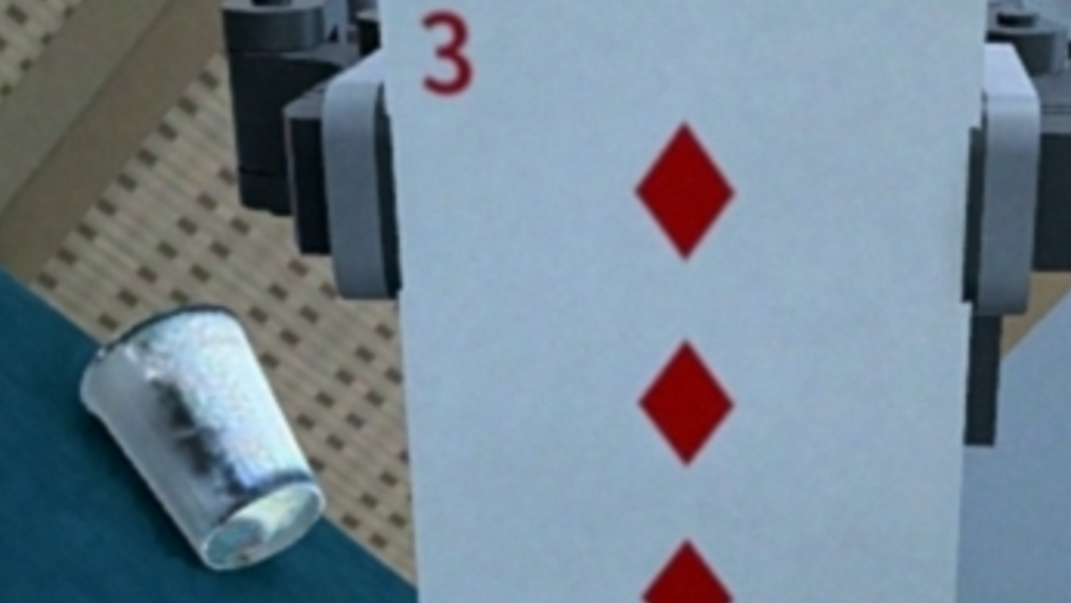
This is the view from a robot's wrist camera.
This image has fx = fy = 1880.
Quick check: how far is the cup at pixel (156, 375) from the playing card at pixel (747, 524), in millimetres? 631
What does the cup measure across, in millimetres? 63
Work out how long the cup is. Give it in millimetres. 111
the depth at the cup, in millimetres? 773
